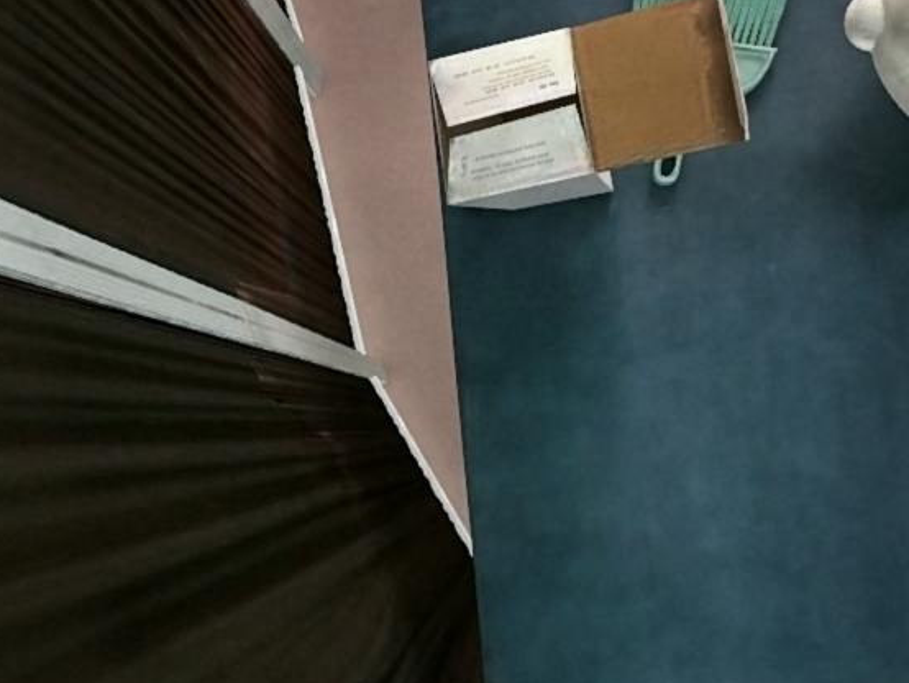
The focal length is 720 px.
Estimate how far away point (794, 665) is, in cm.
52.5
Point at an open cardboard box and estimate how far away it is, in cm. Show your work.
Location: (653, 69)
Endpoints: (439, 146), (738, 70)
Apparent size = sqrt((738 - 439)**2 + (146 - 70)**2) = 309 px
Physical size ~ 19.9 cm
Distance = focal length * physical size / apparent size = 720 * 19.9 / 309 = 46.4 cm
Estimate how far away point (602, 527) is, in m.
0.57
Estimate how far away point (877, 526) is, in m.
0.53
